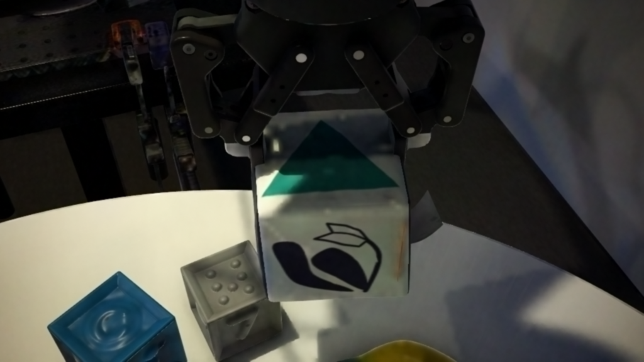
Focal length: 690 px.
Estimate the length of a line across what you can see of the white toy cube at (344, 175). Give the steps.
Actual size ≈ 10.6 cm
Opposite edges: (341, 109), (352, 298)
Apparent size = √((352 - 341)² + (298 - 109)²) = 189 px
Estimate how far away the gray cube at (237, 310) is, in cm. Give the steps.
Actual size ≈ 7.5 cm
Opposite edges: (211, 254), (253, 344)
Apparent size = √((253 - 211)² + (344 - 254)²) = 99 px
Distance = focal length · actual size / apparent size = 690 · 7.5 / 99 = 52.3 cm
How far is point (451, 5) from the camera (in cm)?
31.9
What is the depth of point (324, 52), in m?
0.313
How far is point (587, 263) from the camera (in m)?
1.480
